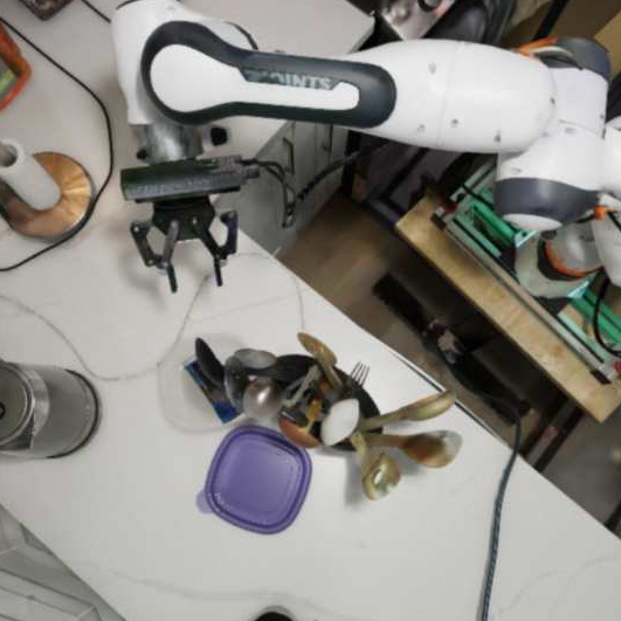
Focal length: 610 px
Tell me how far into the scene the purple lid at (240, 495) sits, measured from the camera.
41.2 in
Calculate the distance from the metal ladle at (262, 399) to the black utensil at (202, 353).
3.9 in
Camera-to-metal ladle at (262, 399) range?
31.7 in
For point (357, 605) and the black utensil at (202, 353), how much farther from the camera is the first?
7.8 in
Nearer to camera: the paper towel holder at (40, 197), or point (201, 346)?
point (201, 346)
